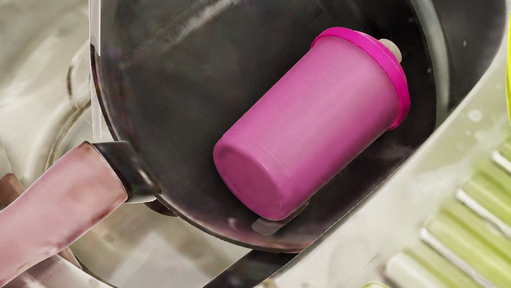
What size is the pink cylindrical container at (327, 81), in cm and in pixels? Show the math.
Physical span: about 12.3 cm
Opposite edges: (238, 199), (376, 62)
Span in the image = sqrt((376 - 238)^2 + (199 - 62)^2) = 194 px
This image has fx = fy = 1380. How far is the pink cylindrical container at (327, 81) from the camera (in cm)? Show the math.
Depth = focal length * physical span / span in the image = 1380 * 12.3 / 194 = 87.5 cm
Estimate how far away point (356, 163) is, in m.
0.931
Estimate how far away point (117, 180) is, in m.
0.803
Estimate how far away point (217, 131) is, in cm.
89.7
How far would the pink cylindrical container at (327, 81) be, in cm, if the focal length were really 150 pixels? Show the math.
Depth = focal length * physical span / span in the image = 150 * 12.3 / 194 = 9.5 cm
